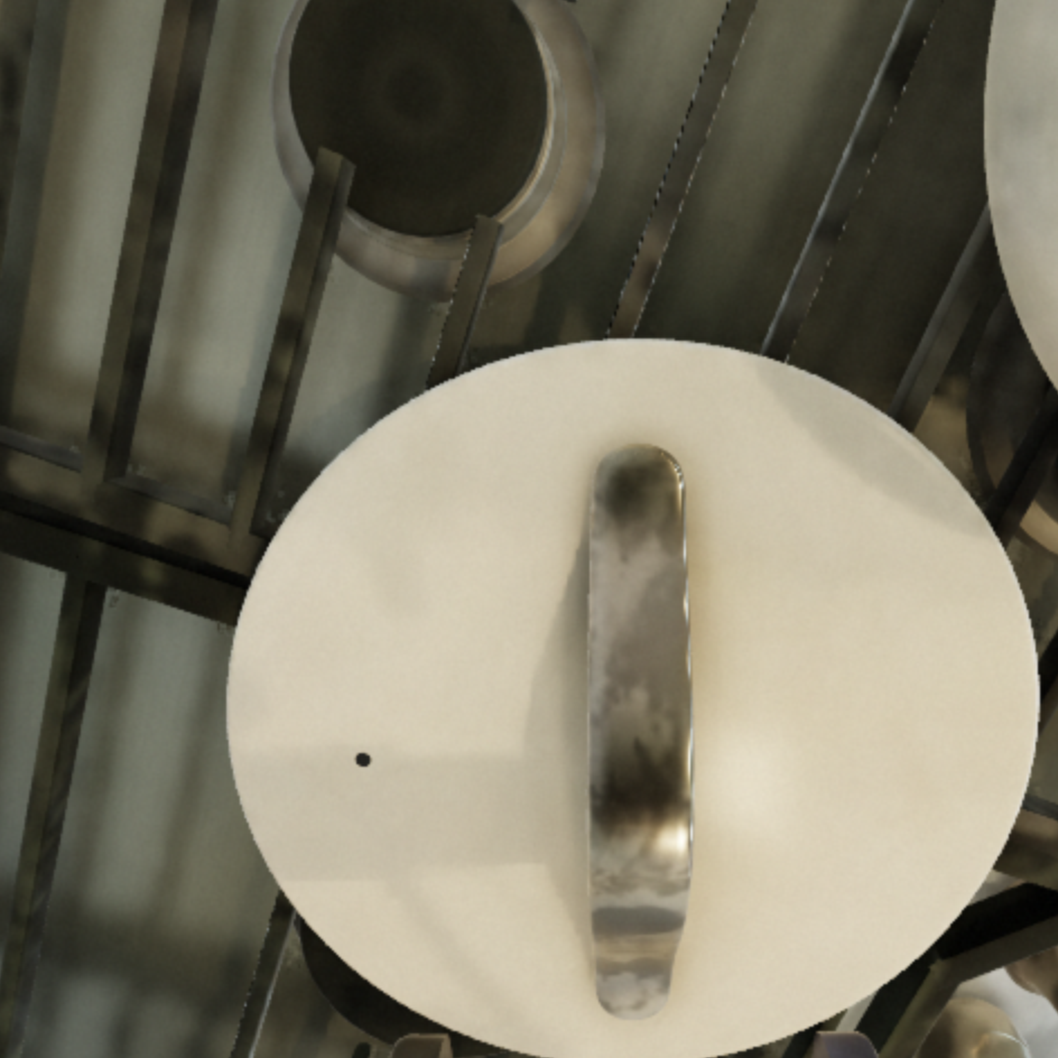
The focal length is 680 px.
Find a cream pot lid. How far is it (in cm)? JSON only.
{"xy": [606, 787], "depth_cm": 13.7}
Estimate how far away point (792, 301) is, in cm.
15.1
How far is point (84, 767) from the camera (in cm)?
23.0
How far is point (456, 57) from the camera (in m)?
0.156
